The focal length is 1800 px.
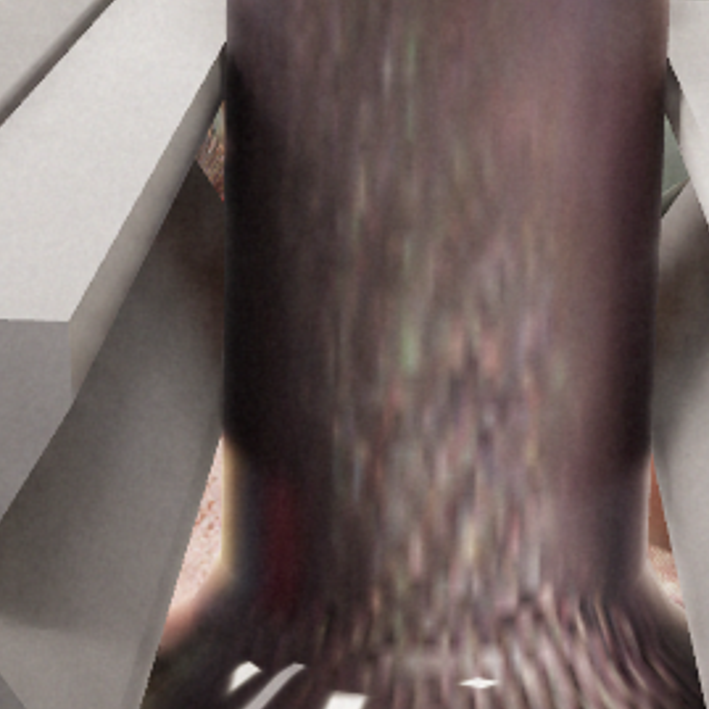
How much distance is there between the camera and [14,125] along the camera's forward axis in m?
0.080

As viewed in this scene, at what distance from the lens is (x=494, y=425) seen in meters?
0.089

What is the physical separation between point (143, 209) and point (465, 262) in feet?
0.068

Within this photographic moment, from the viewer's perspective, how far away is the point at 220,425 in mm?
99

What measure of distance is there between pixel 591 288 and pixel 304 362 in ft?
0.049

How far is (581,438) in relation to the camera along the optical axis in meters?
0.091

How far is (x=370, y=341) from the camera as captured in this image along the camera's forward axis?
3.50 inches

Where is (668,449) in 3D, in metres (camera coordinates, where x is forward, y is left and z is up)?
(0.091, -0.016, -0.005)

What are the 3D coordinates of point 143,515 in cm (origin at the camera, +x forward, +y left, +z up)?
(8.1, 0.9, -0.7)

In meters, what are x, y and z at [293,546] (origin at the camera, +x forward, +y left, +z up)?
(0.093, 0.003, -0.010)

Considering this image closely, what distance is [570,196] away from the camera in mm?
88

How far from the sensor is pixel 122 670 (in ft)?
0.238

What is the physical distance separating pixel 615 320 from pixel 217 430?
0.022 meters

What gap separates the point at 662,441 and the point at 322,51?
1.05 inches

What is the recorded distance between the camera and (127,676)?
0.073 meters

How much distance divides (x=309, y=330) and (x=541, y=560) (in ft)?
0.054

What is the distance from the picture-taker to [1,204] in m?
0.070
